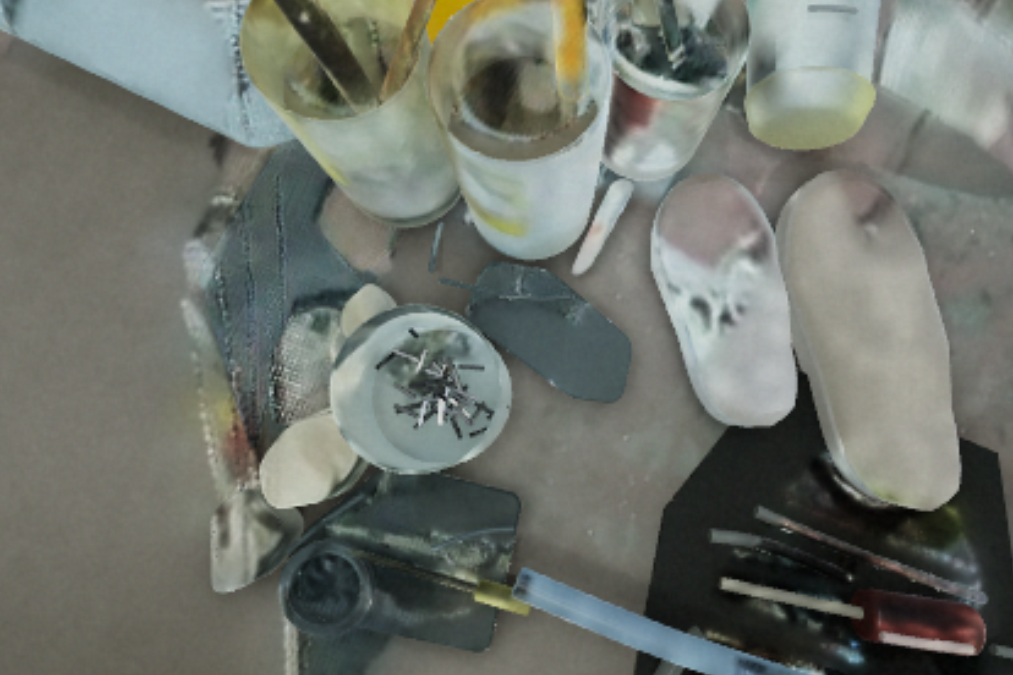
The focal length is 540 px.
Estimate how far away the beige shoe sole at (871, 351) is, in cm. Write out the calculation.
Actual span ≈ 19.8 cm
Opposite edges: (824, 174), (914, 508)
Apparent span = sqrt((914 - 824)^2 + (508 - 174)^2) = 346 px
Depth = focal length * actual span / apparent span = 540 * 19.8 / 346 = 30.9 cm
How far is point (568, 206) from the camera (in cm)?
26.6
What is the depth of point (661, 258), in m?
0.318
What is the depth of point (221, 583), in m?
0.288
